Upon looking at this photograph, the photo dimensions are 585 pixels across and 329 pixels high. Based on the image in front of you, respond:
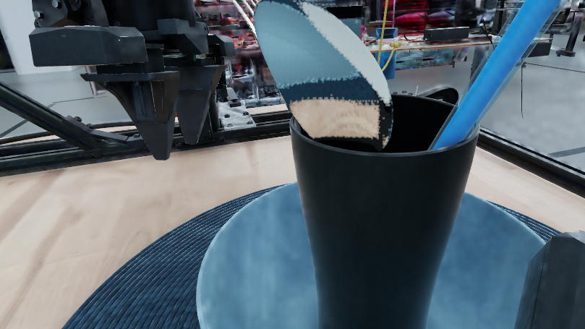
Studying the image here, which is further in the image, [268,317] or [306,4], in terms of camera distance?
[268,317]

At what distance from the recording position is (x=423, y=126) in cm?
16.3

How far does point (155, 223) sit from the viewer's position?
1.069 feet

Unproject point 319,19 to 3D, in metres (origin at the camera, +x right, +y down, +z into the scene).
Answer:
(0.007, -0.035, 0.079)

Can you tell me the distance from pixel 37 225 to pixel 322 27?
0.371 metres

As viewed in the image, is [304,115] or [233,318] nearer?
[304,115]

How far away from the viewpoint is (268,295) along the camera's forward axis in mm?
212

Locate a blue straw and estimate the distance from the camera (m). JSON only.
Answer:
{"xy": [479, 94], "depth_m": 0.097}

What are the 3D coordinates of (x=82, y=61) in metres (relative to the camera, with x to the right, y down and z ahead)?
(-0.114, -0.056, 0.186)

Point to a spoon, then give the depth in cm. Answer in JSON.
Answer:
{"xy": [358, 90], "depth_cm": 10.1}

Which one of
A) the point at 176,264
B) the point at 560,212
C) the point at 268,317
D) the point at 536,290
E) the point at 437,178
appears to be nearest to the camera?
the point at 536,290

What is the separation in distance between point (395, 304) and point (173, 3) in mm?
239

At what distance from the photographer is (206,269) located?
0.540 feet

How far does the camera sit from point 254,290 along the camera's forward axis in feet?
0.673

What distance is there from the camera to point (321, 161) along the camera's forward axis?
0.387 feet

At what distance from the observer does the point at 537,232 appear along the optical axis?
26.5 cm

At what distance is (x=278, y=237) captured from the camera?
0.751 ft

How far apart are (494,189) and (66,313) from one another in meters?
0.384

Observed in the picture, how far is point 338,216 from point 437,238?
41 millimetres
